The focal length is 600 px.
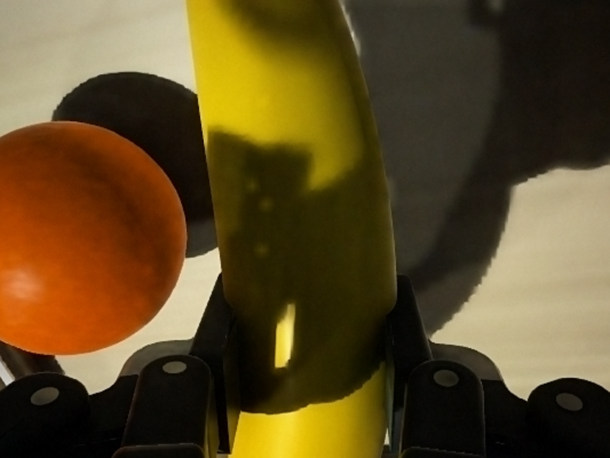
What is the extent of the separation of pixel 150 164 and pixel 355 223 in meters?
0.091

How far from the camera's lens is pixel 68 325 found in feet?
0.550

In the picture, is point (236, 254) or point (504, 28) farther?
point (504, 28)

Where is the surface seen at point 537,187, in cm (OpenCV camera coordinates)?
(7.2, -1.3, 18.5)

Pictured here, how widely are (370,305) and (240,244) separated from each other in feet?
0.091

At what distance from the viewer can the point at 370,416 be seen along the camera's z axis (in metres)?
0.124

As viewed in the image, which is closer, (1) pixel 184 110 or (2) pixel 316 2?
(2) pixel 316 2

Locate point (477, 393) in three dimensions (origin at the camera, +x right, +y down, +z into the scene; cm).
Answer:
(2.7, 2.6, 9.4)

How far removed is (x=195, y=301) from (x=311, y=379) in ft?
0.442

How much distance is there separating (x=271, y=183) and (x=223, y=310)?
0.096ft

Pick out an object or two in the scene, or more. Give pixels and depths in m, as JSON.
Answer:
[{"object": "orange fruit", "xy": [38, 215], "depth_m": 0.159}]

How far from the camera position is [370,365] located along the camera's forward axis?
0.120 meters

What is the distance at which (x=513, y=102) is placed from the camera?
0.173m

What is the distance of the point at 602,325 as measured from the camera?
0.673 ft

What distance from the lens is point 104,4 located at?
0.187m

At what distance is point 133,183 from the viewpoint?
0.172m

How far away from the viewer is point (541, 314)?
8.20 inches
